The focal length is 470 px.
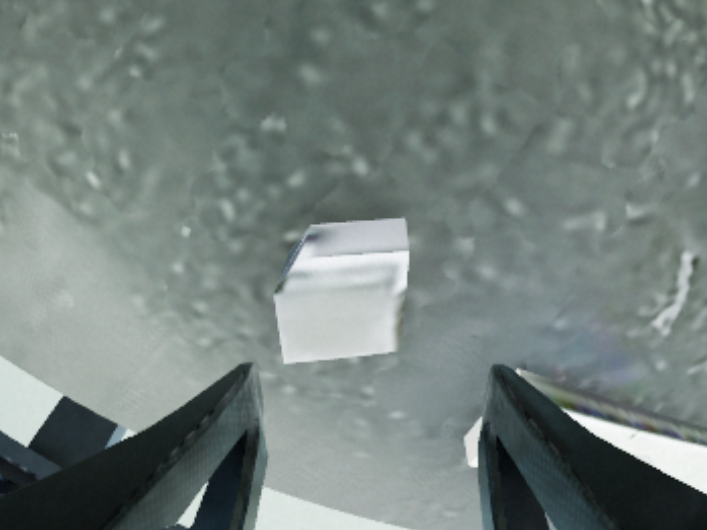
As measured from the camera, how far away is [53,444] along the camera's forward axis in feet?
0.75

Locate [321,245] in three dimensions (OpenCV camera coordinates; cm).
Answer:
(-0.8, -0.5, 11.6)

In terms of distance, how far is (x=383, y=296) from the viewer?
4.47 inches

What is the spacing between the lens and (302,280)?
0.368 ft

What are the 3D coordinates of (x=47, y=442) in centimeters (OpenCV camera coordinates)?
(-18.2, 11.0, 22.6)

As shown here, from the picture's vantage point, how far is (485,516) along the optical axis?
8.3 centimetres

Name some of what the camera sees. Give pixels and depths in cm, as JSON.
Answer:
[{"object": "small grey block", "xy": [323, 308], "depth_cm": 11.7}]

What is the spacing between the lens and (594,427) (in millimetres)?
145

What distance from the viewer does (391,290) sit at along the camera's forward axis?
112mm

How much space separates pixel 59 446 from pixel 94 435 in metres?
0.02

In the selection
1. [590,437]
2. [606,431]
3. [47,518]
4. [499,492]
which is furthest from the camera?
[606,431]

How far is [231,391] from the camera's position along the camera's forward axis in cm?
8.3

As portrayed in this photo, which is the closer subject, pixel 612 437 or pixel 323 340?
pixel 323 340

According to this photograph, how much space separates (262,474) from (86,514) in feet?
0.18

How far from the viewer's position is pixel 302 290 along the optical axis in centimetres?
11.3

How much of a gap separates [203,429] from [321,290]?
0.05m

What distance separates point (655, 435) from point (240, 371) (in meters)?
0.16

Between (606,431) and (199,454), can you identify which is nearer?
(199,454)
